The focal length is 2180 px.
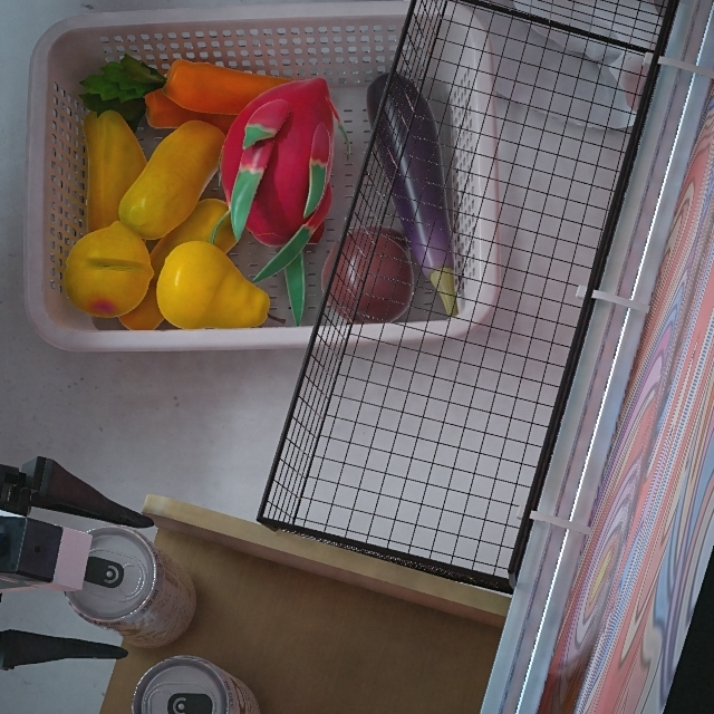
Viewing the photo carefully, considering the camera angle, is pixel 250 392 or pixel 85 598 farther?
pixel 250 392

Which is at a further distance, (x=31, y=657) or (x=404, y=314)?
(x=404, y=314)

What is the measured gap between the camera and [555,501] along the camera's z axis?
3.956 ft

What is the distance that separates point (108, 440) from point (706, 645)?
36.55 inches

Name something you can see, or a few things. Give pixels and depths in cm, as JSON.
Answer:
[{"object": "yellow rounded fruit", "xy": [123, 264], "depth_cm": 163.5}, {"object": "silver can", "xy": [122, 606], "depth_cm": 119.8}, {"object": "yellow elongated food", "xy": [192, 164], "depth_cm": 167.5}, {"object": "black wire basket", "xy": [480, 579], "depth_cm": 124.3}, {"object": "yellow pear", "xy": [195, 275], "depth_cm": 161.9}, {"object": "orange carrot", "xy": [227, 84], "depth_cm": 168.7}]

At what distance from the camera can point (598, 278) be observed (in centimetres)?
123.0

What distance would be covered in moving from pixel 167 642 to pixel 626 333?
33.9 centimetres

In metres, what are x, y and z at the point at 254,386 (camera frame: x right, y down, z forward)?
(-0.080, 0.023, 1.696)

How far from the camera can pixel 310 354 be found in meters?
1.242

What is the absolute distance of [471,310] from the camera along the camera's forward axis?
1589 mm

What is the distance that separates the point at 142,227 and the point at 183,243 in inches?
1.43

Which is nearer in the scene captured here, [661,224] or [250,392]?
[661,224]

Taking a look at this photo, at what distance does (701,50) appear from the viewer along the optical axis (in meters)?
1.255

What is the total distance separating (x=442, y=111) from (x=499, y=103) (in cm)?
4.6

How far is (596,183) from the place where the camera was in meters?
1.713

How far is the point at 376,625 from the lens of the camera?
4.360 ft

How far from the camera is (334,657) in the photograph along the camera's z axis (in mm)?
1326

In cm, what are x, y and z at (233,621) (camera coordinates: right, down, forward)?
(-7.6, 16.2, 133.5)
